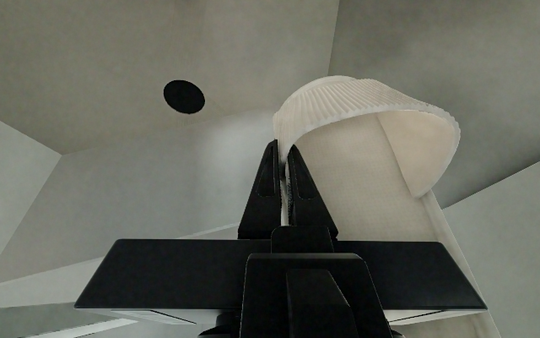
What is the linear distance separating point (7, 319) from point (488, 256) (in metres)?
0.260

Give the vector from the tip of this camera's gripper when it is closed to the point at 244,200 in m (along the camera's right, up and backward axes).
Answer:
(-0.046, -0.063, -0.134)

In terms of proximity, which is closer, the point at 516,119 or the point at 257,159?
the point at 516,119

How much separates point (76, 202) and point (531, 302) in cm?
50.4

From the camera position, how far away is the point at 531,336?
87 mm

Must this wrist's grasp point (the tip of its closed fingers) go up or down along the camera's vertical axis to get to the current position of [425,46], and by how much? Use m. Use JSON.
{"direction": "up", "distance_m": 0.094}

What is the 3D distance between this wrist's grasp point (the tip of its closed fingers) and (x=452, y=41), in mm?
159

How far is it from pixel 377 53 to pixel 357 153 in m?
0.160

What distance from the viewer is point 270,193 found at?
86mm

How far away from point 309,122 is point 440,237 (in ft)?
0.302

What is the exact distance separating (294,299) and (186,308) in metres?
0.033

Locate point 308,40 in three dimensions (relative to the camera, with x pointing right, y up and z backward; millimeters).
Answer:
(64, 214, -287)

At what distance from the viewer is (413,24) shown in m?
0.160

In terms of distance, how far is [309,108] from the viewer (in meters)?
0.111

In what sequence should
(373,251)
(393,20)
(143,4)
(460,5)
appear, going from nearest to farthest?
(373,251) → (460,5) → (393,20) → (143,4)

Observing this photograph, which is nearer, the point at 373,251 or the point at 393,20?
the point at 373,251

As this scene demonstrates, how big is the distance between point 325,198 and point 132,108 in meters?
0.375

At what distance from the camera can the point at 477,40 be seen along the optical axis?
0.120 m

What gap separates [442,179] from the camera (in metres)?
0.168

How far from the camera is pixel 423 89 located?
16.4 cm

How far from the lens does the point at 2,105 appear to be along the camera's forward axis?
0.269 m

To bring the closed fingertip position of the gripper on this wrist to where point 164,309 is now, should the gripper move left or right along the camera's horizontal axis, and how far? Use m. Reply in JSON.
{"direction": "left", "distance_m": 0.034}

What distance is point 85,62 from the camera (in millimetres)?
249

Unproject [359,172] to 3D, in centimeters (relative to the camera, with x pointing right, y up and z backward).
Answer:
(6.5, -0.3, -12.5)

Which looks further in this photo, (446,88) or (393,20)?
(393,20)

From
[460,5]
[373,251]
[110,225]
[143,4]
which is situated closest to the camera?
[373,251]

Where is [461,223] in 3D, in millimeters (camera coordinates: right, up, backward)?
(155, -44, -138)
